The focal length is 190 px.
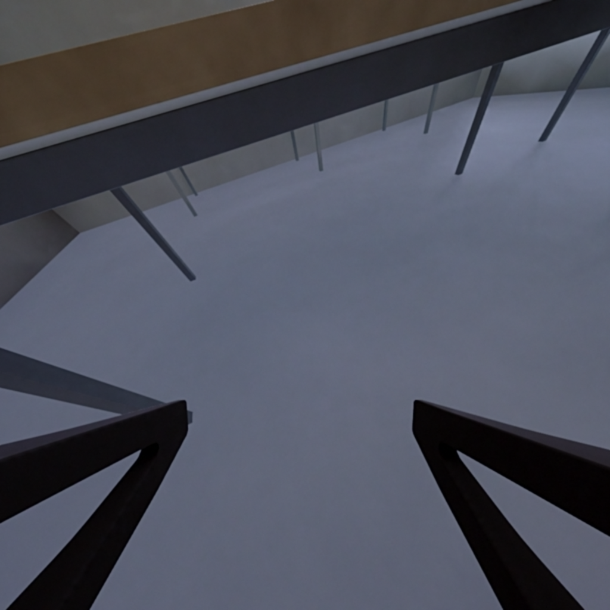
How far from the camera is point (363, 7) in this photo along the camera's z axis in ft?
0.41

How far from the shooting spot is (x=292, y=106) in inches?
9.06

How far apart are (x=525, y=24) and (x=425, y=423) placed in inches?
21.66

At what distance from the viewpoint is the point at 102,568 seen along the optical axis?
0.04 m

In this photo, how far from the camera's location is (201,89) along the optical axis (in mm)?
122

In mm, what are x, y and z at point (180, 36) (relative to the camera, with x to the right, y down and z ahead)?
(-71, -154, 107)

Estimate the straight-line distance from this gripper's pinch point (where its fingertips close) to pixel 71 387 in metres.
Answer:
0.59

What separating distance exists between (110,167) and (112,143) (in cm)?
2.4

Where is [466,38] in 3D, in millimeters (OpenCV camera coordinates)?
(216, -356, 249)

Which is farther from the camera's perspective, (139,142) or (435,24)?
(139,142)

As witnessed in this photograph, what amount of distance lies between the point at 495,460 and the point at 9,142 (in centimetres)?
26.0

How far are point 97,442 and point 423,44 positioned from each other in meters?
0.46

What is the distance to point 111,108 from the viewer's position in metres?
0.11

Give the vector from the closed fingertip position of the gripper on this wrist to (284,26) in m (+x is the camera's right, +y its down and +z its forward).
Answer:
(-0.011, -0.219, 0.043)

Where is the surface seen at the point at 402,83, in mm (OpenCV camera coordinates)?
(133, -303, 255)

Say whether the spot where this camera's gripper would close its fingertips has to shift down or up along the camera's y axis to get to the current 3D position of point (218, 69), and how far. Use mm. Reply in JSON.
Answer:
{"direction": "up", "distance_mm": 194}

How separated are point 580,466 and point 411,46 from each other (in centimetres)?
41.6

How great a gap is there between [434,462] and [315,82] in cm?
35.9

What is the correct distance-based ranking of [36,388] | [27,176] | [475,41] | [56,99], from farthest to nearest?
1. [36,388]
2. [475,41]
3. [27,176]
4. [56,99]

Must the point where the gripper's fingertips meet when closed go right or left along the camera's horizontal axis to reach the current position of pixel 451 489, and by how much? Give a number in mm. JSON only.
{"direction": "right", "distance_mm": 45}

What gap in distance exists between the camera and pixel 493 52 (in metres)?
0.27

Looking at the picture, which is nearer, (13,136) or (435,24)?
(13,136)

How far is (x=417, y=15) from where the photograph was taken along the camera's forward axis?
13.6cm

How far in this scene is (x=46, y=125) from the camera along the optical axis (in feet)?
0.36

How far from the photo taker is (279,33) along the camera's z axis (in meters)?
0.12

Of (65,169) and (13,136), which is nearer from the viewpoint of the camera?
(13,136)

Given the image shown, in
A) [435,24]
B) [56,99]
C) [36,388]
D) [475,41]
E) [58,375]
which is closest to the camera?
[56,99]
